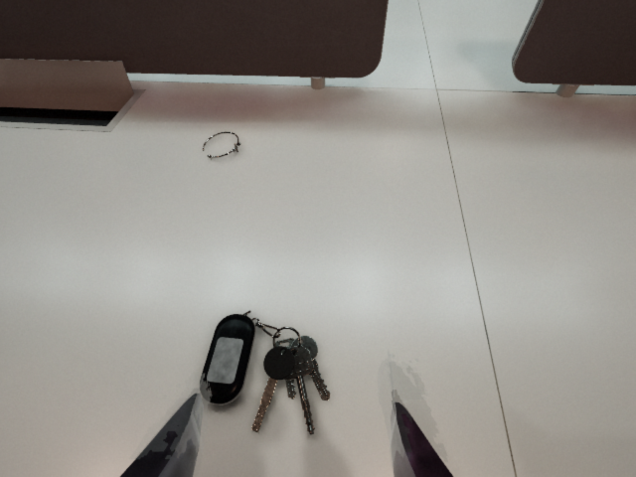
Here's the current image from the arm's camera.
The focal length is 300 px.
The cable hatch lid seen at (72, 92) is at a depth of 54.0 centimeters.
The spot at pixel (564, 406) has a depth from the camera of 23.4 centimeters.
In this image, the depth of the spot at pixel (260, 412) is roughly 23.5 centimeters.
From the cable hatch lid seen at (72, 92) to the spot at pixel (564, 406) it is 80.1 centimeters.
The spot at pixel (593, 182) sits 37.1 centimeters from the camera.
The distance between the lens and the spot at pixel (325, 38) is 45.5 centimeters.
